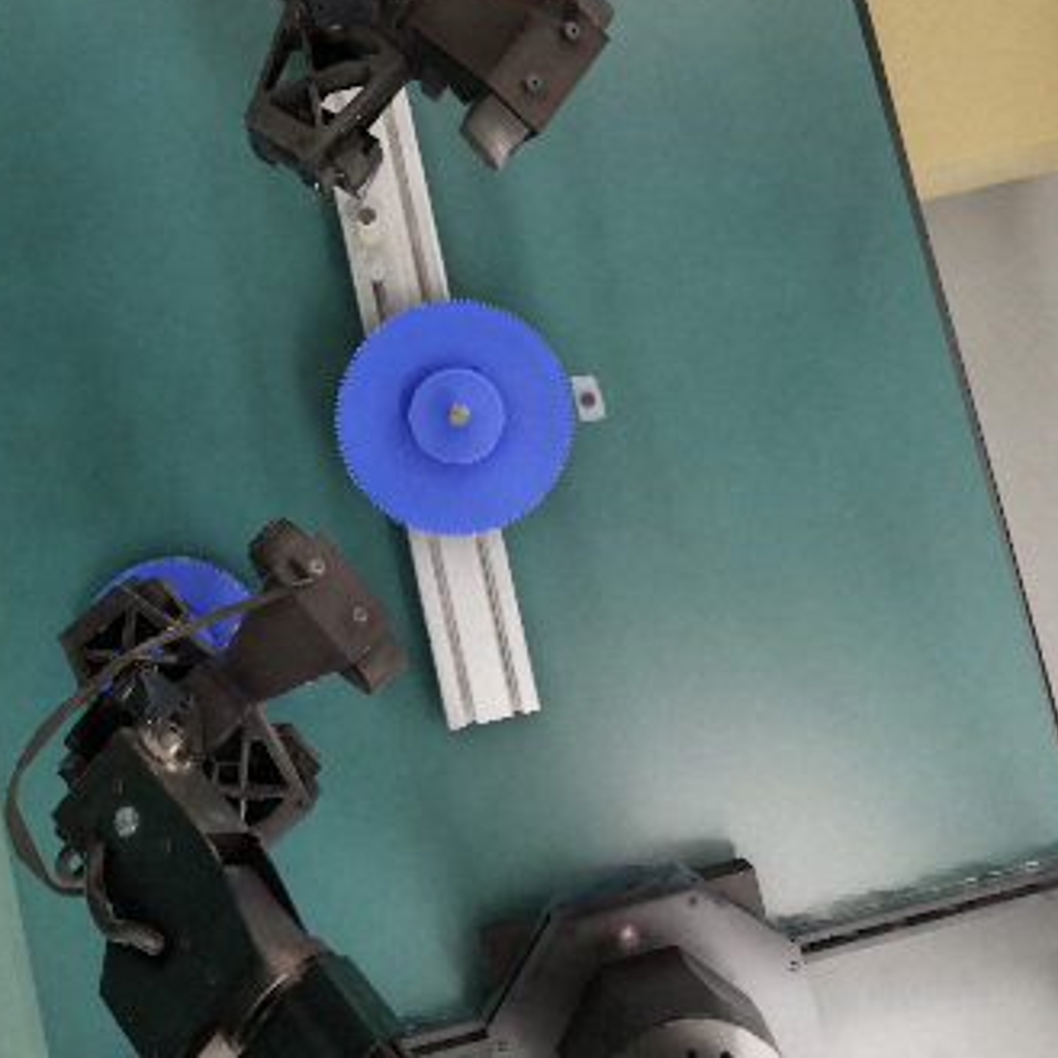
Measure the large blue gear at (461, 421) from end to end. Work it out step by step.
Real size ≈ 14.8 cm
Edges: (350, 365), (559, 470)
Apparent size = √((559 − 350)² + (470 − 365)²) = 234 px
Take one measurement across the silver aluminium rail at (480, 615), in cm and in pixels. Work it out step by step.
Real size ≈ 5.9 cm
Edges: (428, 627), (517, 608)
Apparent size = √((517 − 428)² + (627 − 608)²) = 91 px
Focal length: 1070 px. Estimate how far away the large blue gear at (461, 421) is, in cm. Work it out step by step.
Distance from the camera = focal length × real size / apparent size = 1070 × 14.8 / 234 = 67.7 cm
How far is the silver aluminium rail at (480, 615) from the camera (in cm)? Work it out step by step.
Distance from the camera = focal length × real size / apparent size = 1070 × 5.9 / 91 = 69.4 cm
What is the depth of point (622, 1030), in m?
0.612
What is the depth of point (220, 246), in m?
0.737
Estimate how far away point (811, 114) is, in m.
0.763
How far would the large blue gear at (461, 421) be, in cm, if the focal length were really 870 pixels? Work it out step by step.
Distance from the camera = focal length × real size / apparent size = 870 × 14.8 / 234 = 55.0 cm
